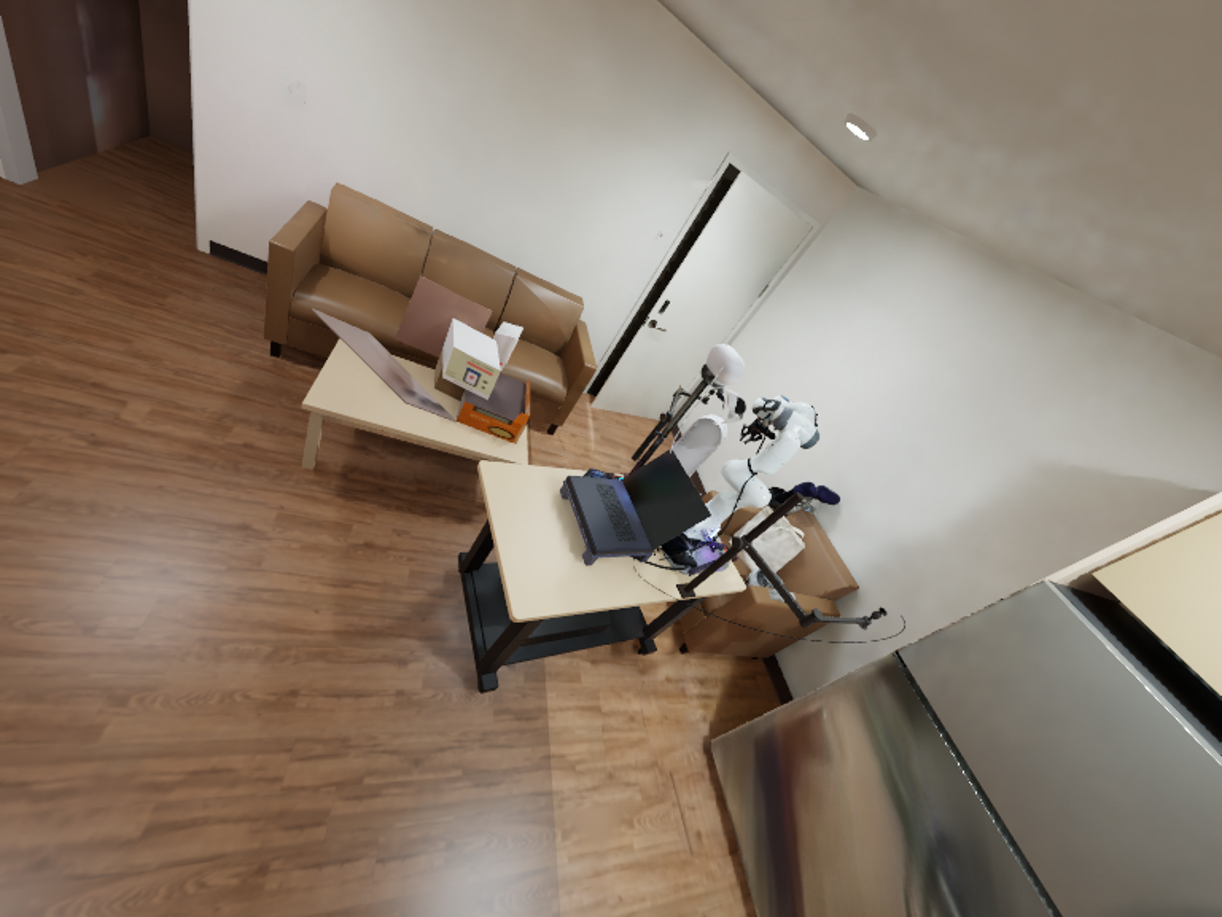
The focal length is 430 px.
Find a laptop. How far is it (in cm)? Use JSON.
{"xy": [608, 511], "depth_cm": 174.6}
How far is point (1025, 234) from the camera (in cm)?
181.7
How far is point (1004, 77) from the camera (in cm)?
100.3
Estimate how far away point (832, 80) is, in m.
1.717
